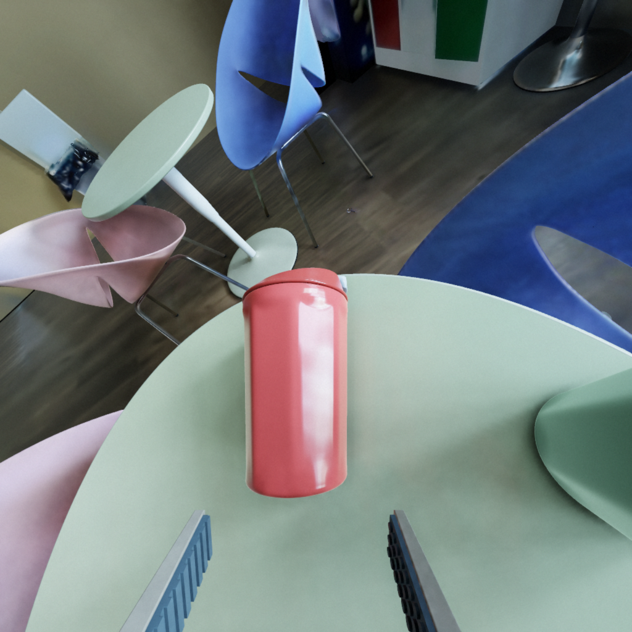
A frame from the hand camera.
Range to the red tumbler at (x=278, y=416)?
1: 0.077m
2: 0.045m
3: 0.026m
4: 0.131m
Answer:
4
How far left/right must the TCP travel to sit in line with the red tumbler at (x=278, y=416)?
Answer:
0.015m to the left
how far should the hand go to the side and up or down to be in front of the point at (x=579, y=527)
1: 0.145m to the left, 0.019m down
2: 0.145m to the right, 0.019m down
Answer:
2
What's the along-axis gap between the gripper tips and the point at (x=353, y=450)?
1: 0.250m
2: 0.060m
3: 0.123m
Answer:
2
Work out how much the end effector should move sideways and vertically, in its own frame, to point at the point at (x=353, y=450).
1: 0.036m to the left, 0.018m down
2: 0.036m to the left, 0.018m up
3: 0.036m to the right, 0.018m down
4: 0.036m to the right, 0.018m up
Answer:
3
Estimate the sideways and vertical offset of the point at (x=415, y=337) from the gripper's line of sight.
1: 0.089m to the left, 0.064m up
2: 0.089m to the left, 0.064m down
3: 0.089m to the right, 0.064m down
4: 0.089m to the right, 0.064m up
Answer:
4
